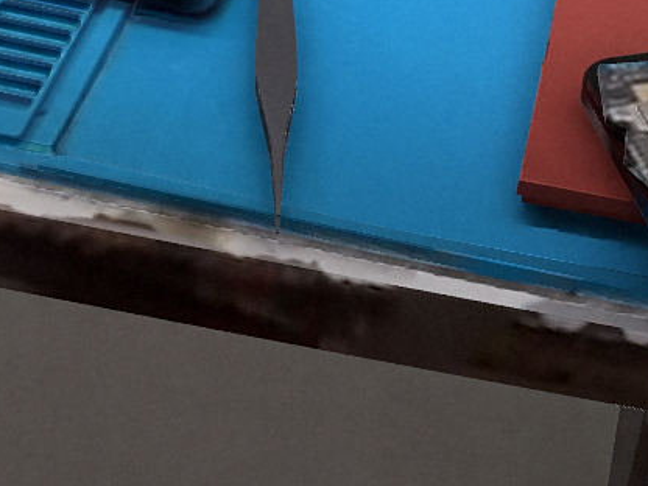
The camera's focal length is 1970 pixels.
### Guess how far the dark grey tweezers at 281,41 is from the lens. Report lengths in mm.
457

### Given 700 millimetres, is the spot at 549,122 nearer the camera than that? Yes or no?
Yes

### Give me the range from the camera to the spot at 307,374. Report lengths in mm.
1197

